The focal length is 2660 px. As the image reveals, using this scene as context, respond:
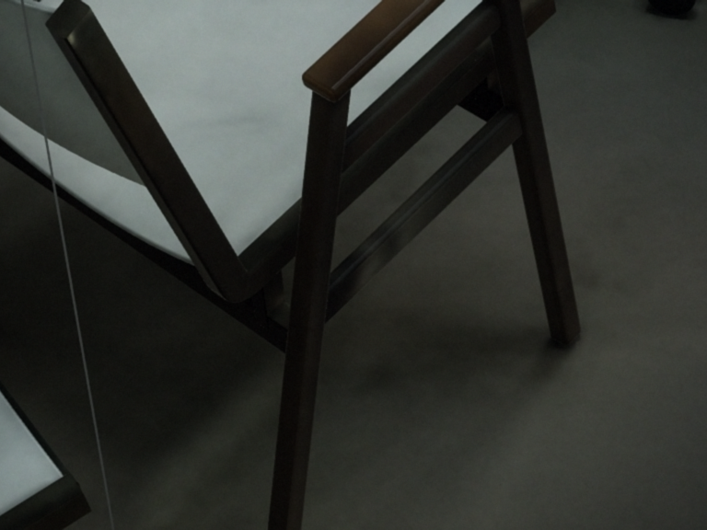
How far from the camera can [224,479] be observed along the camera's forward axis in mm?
2672

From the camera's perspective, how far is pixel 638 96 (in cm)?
306.2

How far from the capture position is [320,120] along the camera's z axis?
2.254 meters

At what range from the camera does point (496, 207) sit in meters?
2.939

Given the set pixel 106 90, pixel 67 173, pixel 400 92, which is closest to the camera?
pixel 106 90

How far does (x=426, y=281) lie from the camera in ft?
9.389

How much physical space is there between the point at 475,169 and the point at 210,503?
45.0cm

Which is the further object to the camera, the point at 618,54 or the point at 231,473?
the point at 618,54

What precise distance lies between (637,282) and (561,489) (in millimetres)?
303

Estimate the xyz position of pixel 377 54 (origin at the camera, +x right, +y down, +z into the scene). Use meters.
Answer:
(0.021, -0.177, 2.241)

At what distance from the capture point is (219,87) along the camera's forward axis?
2564mm

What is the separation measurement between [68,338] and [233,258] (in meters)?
0.545

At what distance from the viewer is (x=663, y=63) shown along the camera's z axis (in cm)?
310.1

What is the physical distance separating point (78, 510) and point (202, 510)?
0.563m

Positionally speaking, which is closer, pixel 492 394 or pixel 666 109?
pixel 492 394

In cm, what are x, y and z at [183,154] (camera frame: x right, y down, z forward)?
(-16.1, -10.5, 251.8)

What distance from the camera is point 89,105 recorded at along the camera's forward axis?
219.3 centimetres

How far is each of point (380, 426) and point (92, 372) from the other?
1.032 ft

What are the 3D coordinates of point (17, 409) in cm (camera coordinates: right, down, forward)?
(-28.0, 12.0, 221.5)

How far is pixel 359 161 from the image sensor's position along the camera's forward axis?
2413 mm

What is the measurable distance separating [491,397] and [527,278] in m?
0.179

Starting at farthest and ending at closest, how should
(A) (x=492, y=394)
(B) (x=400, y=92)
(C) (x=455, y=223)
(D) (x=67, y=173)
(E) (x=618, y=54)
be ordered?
1. (E) (x=618, y=54)
2. (C) (x=455, y=223)
3. (A) (x=492, y=394)
4. (D) (x=67, y=173)
5. (B) (x=400, y=92)
